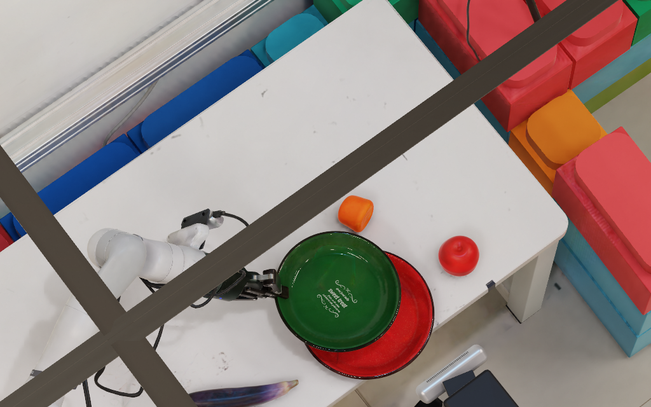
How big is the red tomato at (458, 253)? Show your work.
Real size ≈ 7.6 cm
Opposite edges: (458, 235), (458, 276)
Size in pixels = 276 - 235 = 41 px
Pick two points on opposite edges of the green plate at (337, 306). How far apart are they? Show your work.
Real size ≈ 22.5 cm
Opposite edges: (337, 231), (337, 352)
Size in pixels = 352 - 231 = 121 px
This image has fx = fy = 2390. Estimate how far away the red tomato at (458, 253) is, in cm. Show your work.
Distance from the camera = focal length · real size / size in pixels = 2390 · 7.6 / 41 = 443.0 cm
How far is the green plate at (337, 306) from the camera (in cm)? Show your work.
Distance from the camera = focal length · real size / size in pixels = 2390 · 22.5 / 121 = 444.4 cm
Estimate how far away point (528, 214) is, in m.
4.421
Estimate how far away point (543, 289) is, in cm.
477.0
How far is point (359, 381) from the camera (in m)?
4.321
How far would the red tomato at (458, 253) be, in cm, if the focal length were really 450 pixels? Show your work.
Distance from the camera = focal length · real size / size in pixels = 450 · 7.6 / 41 = 83.4 cm
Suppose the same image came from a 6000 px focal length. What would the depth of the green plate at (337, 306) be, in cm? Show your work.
Distance from the camera = focal length · real size / size in pixels = 6000 · 22.5 / 121 = 1115.7 cm
